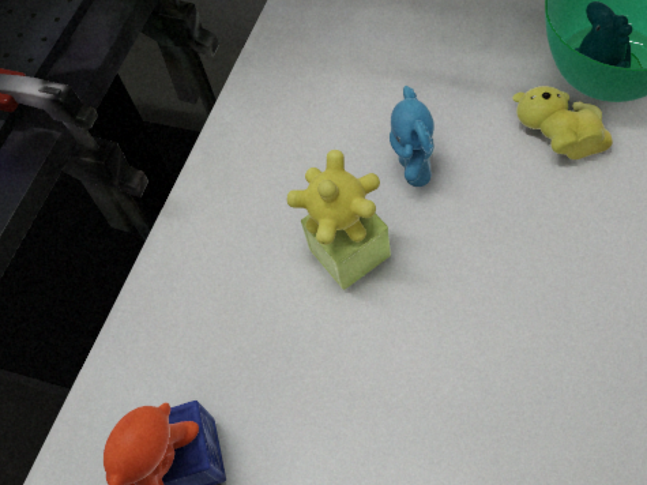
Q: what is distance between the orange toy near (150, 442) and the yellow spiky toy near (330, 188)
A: roughly 21.8 centimetres
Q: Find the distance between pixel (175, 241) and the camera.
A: roughly 67.0 centimetres
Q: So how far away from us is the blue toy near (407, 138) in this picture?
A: roughly 60.9 centimetres
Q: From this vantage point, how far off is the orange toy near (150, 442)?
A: roughly 45.1 centimetres
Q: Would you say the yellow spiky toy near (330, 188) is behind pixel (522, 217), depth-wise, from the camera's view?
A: no
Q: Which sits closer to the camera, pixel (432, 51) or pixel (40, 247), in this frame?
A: pixel (432, 51)
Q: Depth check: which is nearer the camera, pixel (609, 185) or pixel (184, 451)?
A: pixel (184, 451)
